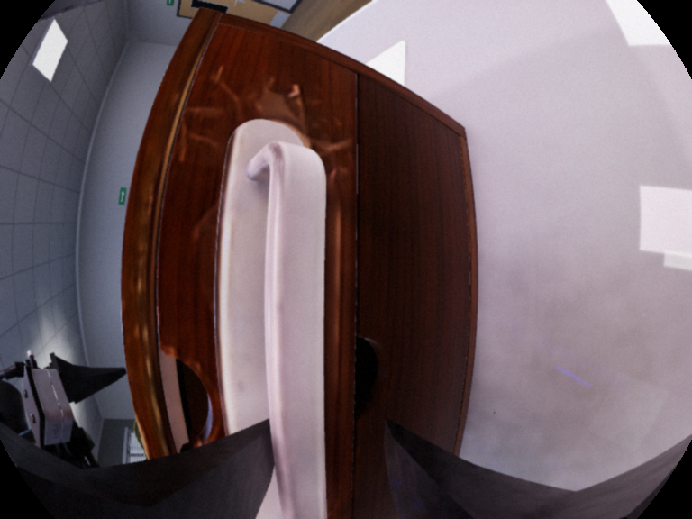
Prompt: When you look at this picture and think about how far things are from the camera, which would you say is nearer, the spot at (251,385) or the spot at (393,95)?
Response: spot at (251,385)

Prompt: When you look at this picture and think about how far things are from the camera, which would you say is nearer, the spot at (149,408) or the spot at (339,514)?
Response: spot at (149,408)

Prompt: When you look at this picture and think about how far things are from the camera, which would you say is nearer, the spot at (304,119) or the spot at (222,357)?
Response: spot at (222,357)

Prompt: please estimate depth for the spot at (189,185)
(Unit: mm) Number only.
Response: 80

Prompt: Judging from the image, how far is the spot at (149,408) from the spot at (339,514)? (Unit: mm) Number only.
Response: 121

